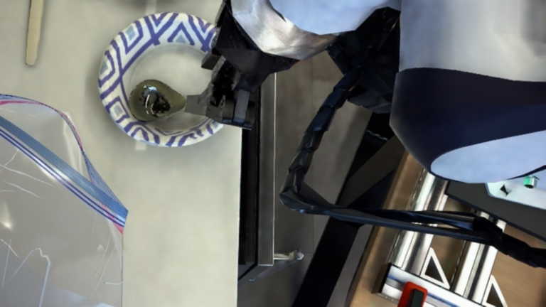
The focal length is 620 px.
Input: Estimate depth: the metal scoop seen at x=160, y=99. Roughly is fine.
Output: Looks like 26 in.
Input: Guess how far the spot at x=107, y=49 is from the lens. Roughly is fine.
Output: Around 25 in.
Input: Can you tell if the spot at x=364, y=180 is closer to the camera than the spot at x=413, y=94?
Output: no
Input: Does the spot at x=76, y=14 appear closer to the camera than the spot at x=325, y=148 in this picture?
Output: yes
